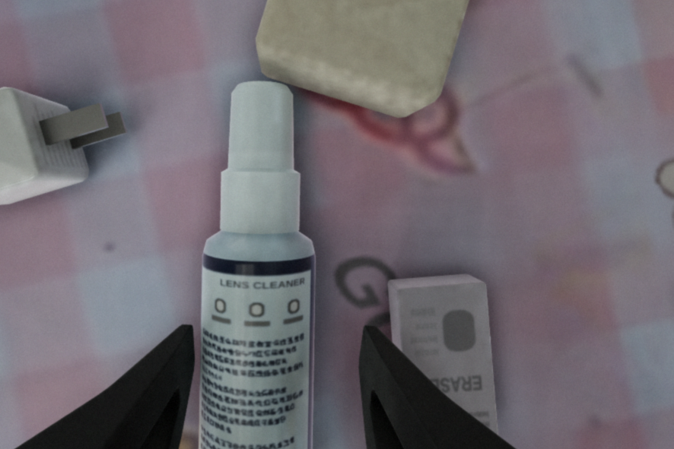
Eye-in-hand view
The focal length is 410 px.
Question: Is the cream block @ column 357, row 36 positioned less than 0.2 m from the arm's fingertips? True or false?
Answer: True.

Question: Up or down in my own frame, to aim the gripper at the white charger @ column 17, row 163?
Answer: Up.

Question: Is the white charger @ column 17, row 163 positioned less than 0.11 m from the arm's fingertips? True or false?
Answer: True.

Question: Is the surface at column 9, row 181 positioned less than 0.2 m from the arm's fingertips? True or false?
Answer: True.

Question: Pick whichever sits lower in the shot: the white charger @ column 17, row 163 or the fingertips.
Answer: The fingertips.

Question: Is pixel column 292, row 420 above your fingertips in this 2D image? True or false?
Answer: False.

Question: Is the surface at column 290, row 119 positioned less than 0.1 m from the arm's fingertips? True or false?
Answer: True.

